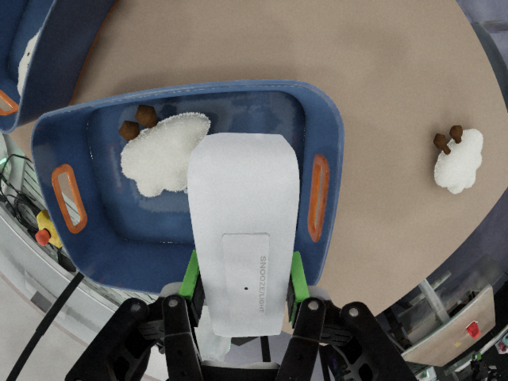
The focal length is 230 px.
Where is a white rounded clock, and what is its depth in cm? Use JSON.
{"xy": [264, 182], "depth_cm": 9.0}
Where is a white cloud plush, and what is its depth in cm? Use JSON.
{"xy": [456, 168], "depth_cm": 21.2}
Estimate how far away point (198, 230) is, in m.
0.098
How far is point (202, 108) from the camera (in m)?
0.217
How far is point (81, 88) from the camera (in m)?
0.210
